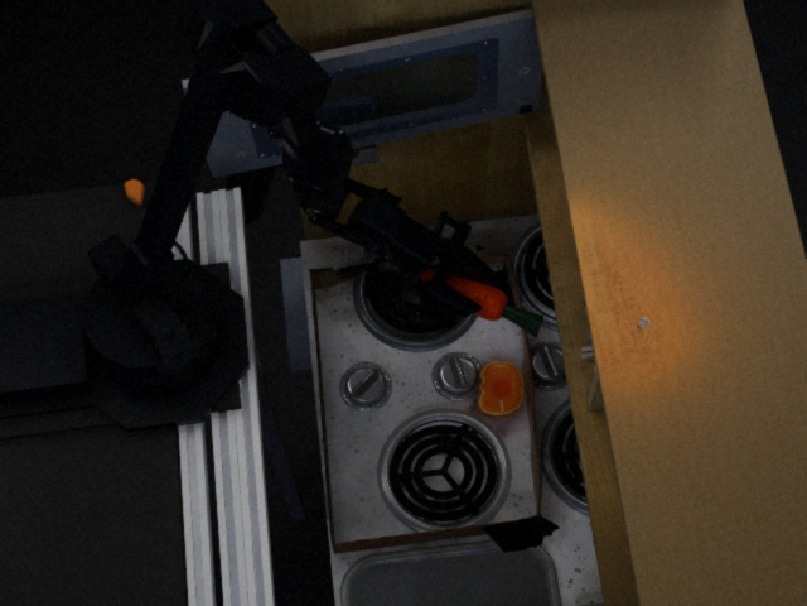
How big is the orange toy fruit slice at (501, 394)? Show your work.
Physical size: about 6.1 cm
Endpoints: (501, 360), (501, 417)
Size in the image = 417 - 360 = 57 px
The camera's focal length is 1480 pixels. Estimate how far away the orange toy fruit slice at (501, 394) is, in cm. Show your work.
Depth = focal length * physical size / size in the image = 1480 * 6.1 / 57 = 158.4 cm
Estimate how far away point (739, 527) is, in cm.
105.6
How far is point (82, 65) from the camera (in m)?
2.44
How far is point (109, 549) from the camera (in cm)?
122.4
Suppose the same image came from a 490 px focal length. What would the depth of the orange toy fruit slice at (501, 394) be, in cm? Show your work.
Depth = focal length * physical size / size in the image = 490 * 6.1 / 57 = 52.4 cm
